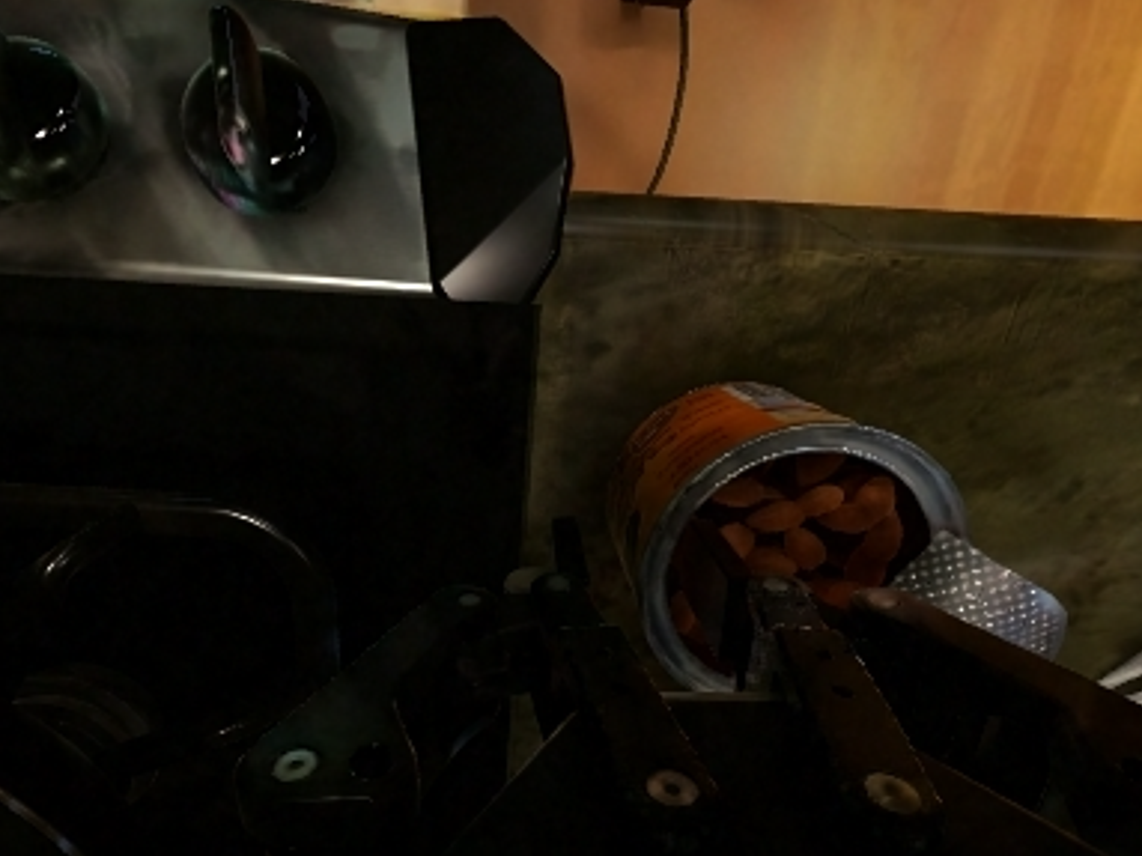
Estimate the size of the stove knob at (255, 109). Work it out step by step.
Real size ≈ 4.6 cm
Endpoints: (194, 171), (299, 65)
Size in pixels = √((299 − 194)² + (171 − 65)²) = 149 px
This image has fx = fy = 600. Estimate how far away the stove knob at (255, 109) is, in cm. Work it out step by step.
Distance = focal length × real size ÷ size in pixels = 600 × 4.6 ÷ 149 = 18.5 cm
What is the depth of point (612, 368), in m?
0.20
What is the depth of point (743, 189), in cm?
100.4
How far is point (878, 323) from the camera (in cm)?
19.7
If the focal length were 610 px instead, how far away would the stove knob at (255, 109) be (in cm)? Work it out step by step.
Distance = focal length × real size ÷ size in pixels = 610 × 4.6 ÷ 149 = 18.8 cm
